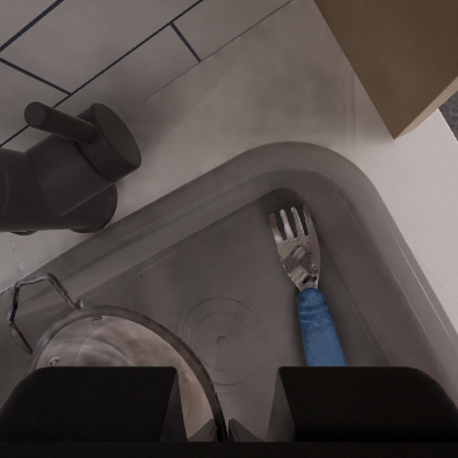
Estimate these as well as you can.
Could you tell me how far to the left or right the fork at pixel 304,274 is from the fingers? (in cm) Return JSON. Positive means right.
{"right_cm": 5.0}
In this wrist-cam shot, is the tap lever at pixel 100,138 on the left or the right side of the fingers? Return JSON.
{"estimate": "left"}
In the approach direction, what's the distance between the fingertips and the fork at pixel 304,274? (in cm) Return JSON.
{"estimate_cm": 8.9}
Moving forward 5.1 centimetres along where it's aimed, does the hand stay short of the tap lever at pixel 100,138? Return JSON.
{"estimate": false}
